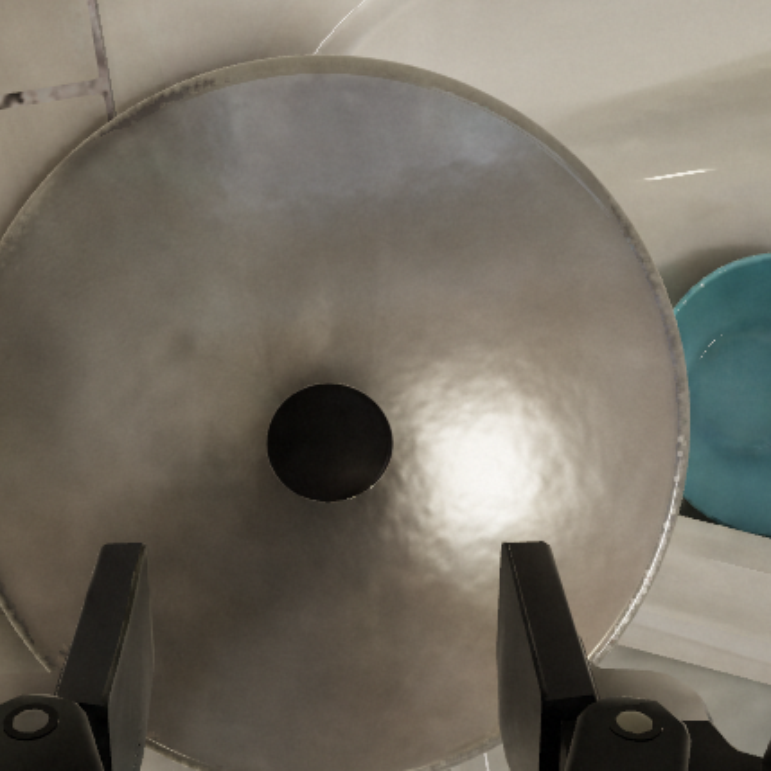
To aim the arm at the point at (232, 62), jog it 0.019 m to the left and 0.058 m up.
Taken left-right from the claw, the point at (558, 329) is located 0.049 m to the right.
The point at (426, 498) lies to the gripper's right.
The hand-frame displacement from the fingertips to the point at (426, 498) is 0.022 m to the right, 0.023 m down and 0.071 m forward.
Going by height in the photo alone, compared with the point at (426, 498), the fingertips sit lower.
